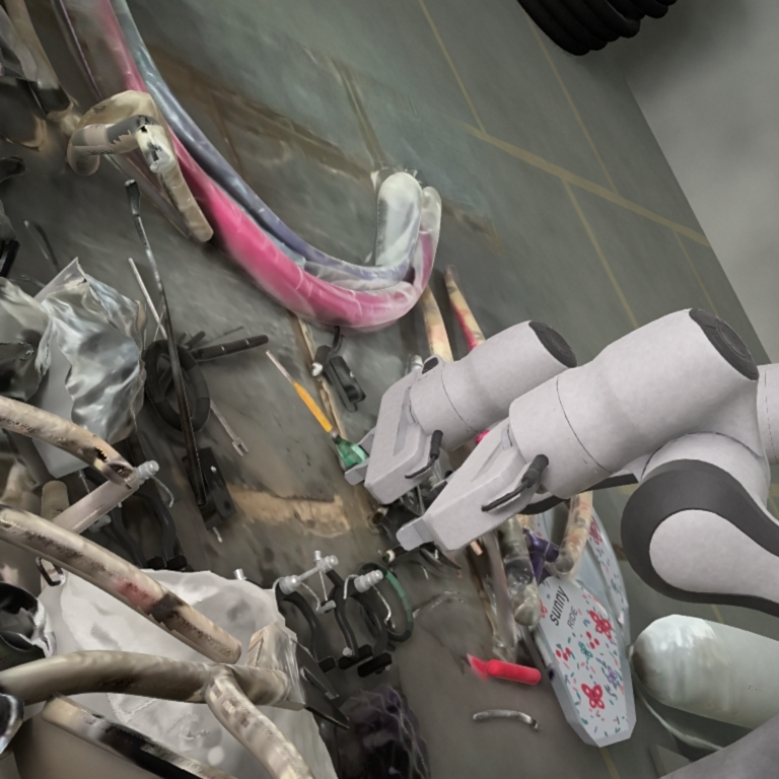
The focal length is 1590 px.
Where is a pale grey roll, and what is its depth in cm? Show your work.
Location: (714, 688)
Edges: (708, 718), (733, 627)
Span in the image = sqrt((733 - 708)**2 + (718 - 627)**2) = 94 px
Physical span ~ 14.3 cm
Depth = focal length * physical span / span in the image = 1590 * 14.3 / 94 = 241.9 cm
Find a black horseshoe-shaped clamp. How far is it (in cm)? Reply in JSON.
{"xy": [284, 593], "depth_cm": 159.4}
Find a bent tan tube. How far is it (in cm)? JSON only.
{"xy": [130, 130], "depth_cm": 144.9}
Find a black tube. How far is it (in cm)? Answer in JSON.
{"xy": [239, 345], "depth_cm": 179.3}
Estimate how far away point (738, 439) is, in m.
1.193
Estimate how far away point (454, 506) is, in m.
1.166
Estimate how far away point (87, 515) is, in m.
1.324
